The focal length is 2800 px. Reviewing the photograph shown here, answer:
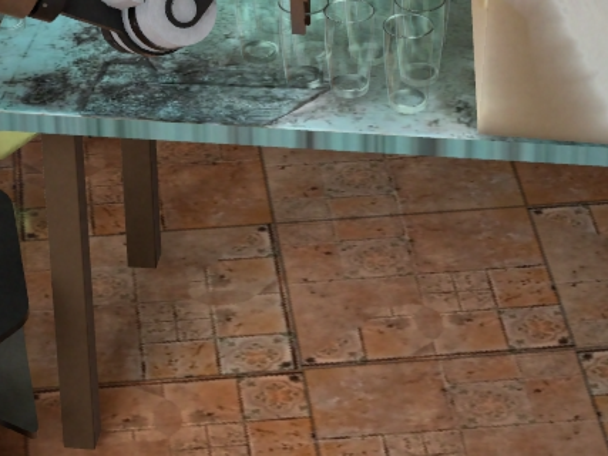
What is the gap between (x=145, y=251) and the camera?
4112 mm

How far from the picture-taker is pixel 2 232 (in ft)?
11.88

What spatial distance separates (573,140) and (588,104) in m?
0.05

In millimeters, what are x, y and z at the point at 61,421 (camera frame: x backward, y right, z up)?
(-3732, -323, -257)

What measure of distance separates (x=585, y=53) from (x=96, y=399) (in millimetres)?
919

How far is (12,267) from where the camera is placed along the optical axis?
3.55 metres

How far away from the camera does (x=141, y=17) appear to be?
9.544 ft

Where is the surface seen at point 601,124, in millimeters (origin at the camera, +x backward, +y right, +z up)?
(-3227, 343, 119)

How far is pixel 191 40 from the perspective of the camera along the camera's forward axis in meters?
2.91

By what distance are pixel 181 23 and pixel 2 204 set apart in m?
0.85

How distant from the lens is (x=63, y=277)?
360.6 cm

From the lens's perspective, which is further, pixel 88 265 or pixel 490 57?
pixel 88 265

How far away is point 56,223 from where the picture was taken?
3.56 meters

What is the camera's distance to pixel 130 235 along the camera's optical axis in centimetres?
410.1

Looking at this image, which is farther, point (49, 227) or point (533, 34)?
point (49, 227)

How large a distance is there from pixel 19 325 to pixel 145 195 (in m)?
0.65

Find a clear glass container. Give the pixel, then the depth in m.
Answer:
(349, 39), 3.291 m

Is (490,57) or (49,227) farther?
(49,227)
